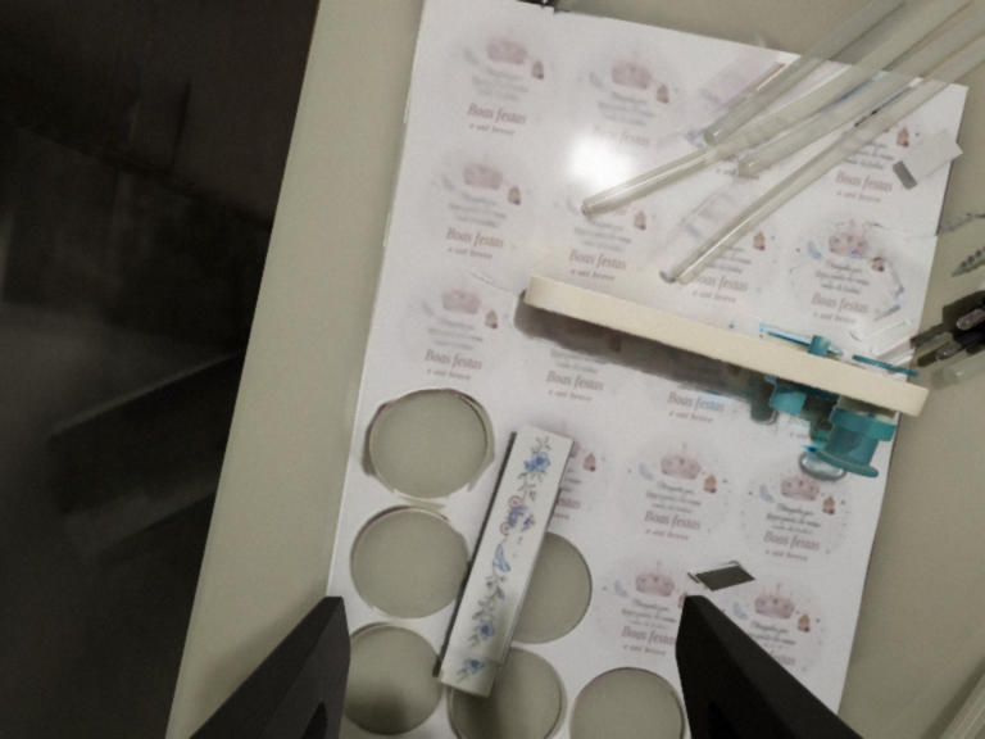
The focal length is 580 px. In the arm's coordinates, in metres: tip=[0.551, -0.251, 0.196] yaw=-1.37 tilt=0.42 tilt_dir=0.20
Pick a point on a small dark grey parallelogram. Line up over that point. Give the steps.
Small dark grey parallelogram: at (716, 575)
Going straight down, the gripper lands at: (501, 464)
Offset right in the picture ≈ 0.084 m
Offset up in the picture ≈ -0.044 m
Picture right, in the arm's axes = (cos(yaw), sin(yaw)) = (cos(-1.37), sin(-1.37)) = (0.199, -0.980)
Picture up, in the arm's axes = (-sin(yaw), cos(yaw)) = (0.980, 0.199)
Move = offset right · picture right + offset up · picture up = 0.084 · (0.199, -0.980) + (-0.044) · (0.980, 0.199) = (-0.026, -0.091) m
New position = tip + move = (0.551, -0.251) + (-0.026, -0.091) = (0.525, -0.342) m
Length of the move = √((-0.026)² + (-0.091)²) = 0.095 m
Already lined up (within 0.02 m)? 0.095 ≥ 0.02, so no
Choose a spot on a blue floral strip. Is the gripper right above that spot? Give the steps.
Blue floral strip: at (499, 572)
Going straight down, the gripper lands at: (501, 464)
Offset right in the picture ≈ -0.001 m
Offset up in the picture ≈ -0.039 m
Picture right, in the arm's axes = (cos(yaw), sin(yaw)) = (cos(-1.37), sin(-1.37)) = (0.199, -0.980)
Picture up, in the arm's axes = (-sin(yaw), cos(yaw)) = (0.980, 0.199)
Move = offset right · picture right + offset up · picture up = -0.001 · (0.199, -0.980) + (-0.039) · (0.980, 0.199) = (-0.038, -0.007) m
New position = tip + move = (0.551, -0.251) + (-0.038, -0.007) = (0.513, -0.258) m
Length of the move = √((-0.038)² + (-0.007)²) = 0.039 m
Lined up (within 0.02 m)? 0.039 ≥ 0.02, so no
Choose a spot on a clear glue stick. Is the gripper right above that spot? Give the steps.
Clear glue stick: at (934, 86)
Going straight down, the gripper lands at: (501, 464)
Offset right in the picture ≈ 0.160 m
Offset up in the picture ≈ 0.142 m
Picture right, in the arm's axes = (cos(yaw), sin(yaw)) = (cos(-1.37), sin(-1.37)) = (0.199, -0.980)
Picture up, in the arm's axes = (-sin(yaw), cos(yaw)) = (0.980, 0.199)
Move = offset right · picture right + offset up · picture up = 0.160 · (0.199, -0.980) + 0.142 · (0.980, 0.199) = (0.171, -0.129) m
New position = tip + move = (0.551, -0.251) + (0.171, -0.129) = (0.722, -0.380) m
Length of the move = √(0.171² + (-0.129)²) = 0.214 m
Lined up (within 0.02 m)? 0.214 ≥ 0.02, so no
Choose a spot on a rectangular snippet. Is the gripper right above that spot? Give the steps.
Rectangular snippet: at (918, 161)
Going straight down, the gripper lands at: (501, 464)
Offset right in the picture ≈ 0.157 m
Offset up in the picture ≈ 0.116 m
Picture right, in the arm's axes = (cos(yaw), sin(yaw)) = (cos(-1.37), sin(-1.37)) = (0.199, -0.980)
Picture up, in the arm's axes = (-sin(yaw), cos(yaw)) = (0.980, 0.199)
Move = offset right · picture right + offset up · picture up = 0.157 · (0.199, -0.980) + 0.116 · (0.980, 0.199) = (0.145, -0.131) m
New position = tip + move = (0.551, -0.251) + (0.145, -0.131) = (0.696, -0.382) m
Length of the move = √(0.145² + (-0.131)²) = 0.195 m
Lined up (within 0.02 m)? 0.195 ≥ 0.02, so no
